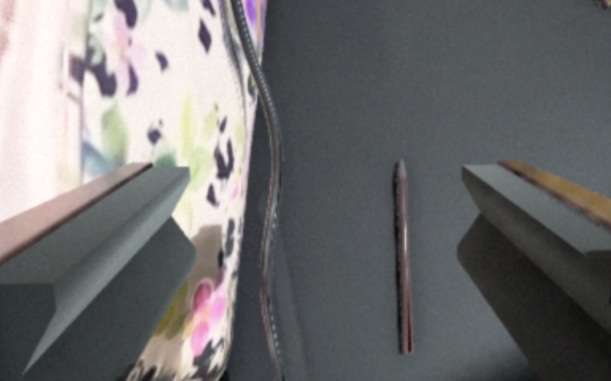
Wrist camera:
Given the slender pencil seen at (403, 213) and the spot at (175, 304), return the one farther from the camera.
The slender pencil seen at (403, 213)

distance from camera to the spot at (281, 369)? In inches, please.
9.2 in

How far off is the black power cord seen at (276, 192) from the slender pencil seen at (403, 213)? In inches, please.
2.9 in

